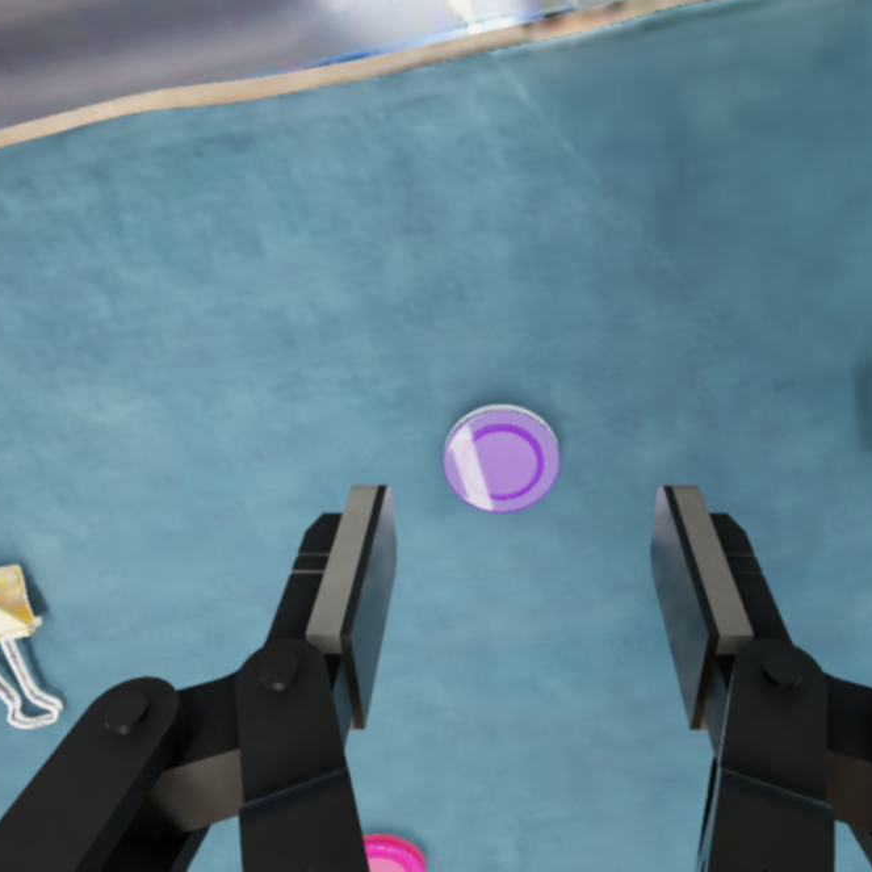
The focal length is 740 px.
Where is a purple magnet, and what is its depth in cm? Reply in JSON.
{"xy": [516, 474], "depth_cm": 19.3}
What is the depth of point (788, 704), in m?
0.097
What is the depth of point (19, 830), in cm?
8.3
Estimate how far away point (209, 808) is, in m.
0.100
